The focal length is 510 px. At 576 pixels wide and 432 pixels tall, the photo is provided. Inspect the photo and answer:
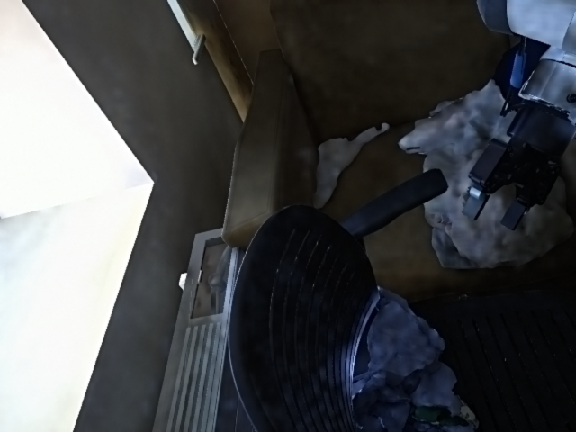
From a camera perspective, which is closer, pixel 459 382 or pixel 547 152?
pixel 547 152

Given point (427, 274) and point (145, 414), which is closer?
point (145, 414)

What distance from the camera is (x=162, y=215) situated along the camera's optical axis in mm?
1106

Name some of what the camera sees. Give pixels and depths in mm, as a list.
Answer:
- black chair (330, 344): 759 mm
- white cloth (342, 148): 1414 mm

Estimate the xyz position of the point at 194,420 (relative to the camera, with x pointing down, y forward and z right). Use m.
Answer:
(0.330, 0.830, -0.150)

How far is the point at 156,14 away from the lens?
128.5 cm

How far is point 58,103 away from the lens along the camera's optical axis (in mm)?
965

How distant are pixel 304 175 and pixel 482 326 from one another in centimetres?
57.6

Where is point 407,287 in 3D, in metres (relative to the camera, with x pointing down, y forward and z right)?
(0.163, 1.174, 0.272)

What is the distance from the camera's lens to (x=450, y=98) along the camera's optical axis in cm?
139.3

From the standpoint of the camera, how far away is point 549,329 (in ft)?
2.94

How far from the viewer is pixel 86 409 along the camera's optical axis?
77.7cm

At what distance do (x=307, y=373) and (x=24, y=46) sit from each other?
0.72 m

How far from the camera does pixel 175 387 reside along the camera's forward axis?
2.910 feet

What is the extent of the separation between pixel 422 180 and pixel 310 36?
0.69 metres

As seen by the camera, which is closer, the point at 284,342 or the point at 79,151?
the point at 284,342

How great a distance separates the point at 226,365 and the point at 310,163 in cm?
68.0

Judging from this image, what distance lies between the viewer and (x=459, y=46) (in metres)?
1.32
